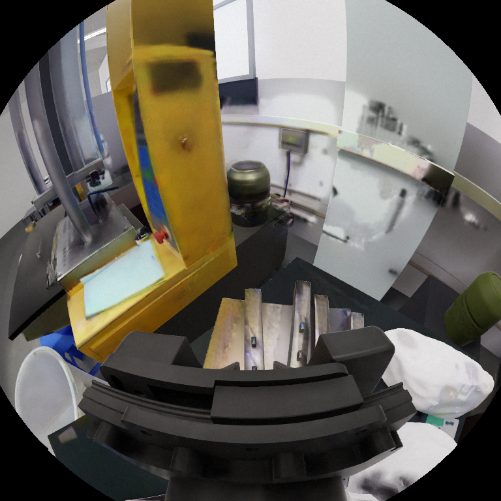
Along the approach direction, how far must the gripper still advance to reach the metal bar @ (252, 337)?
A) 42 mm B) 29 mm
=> B
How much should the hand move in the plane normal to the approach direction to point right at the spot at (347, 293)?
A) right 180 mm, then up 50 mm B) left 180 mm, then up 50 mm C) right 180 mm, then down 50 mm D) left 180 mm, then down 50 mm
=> C
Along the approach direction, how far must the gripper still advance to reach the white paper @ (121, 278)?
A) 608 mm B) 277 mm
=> B
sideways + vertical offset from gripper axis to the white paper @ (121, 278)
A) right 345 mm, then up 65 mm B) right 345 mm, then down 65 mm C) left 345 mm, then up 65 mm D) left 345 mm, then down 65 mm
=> D
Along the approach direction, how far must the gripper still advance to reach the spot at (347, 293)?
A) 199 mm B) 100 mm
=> A
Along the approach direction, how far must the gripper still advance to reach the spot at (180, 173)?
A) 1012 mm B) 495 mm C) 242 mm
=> C
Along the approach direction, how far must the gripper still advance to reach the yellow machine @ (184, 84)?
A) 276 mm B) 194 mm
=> B
